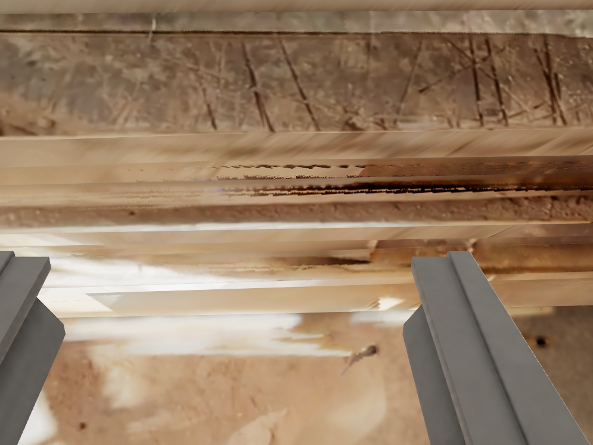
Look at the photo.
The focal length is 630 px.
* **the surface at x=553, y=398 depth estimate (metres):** 0.098
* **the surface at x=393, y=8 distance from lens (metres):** 0.416
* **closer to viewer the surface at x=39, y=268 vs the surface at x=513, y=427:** surface at x=513, y=427
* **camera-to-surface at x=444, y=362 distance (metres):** 0.107
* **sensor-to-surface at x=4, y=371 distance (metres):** 0.118
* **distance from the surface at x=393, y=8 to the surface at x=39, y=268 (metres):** 0.348
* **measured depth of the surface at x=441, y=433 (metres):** 0.113
